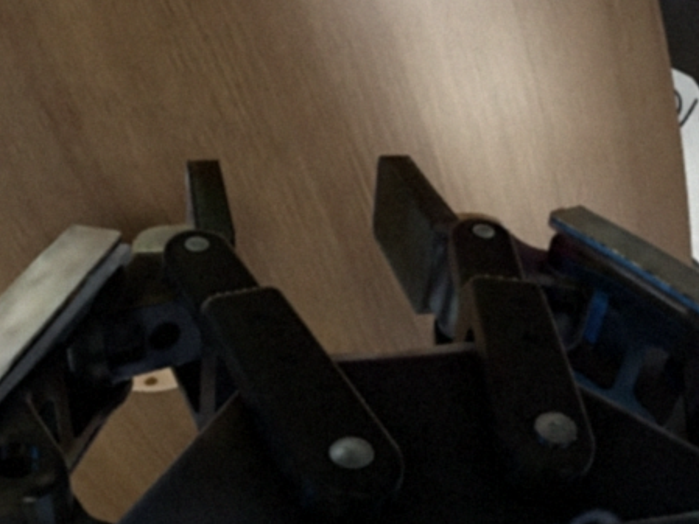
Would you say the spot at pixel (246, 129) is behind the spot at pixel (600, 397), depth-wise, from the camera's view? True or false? True
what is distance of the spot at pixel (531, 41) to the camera About 0.242 metres.
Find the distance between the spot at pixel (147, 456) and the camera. About 0.300 metres.
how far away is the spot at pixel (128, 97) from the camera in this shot The depth is 0.217 metres.
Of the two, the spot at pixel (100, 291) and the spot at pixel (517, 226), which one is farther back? The spot at pixel (517, 226) is further.
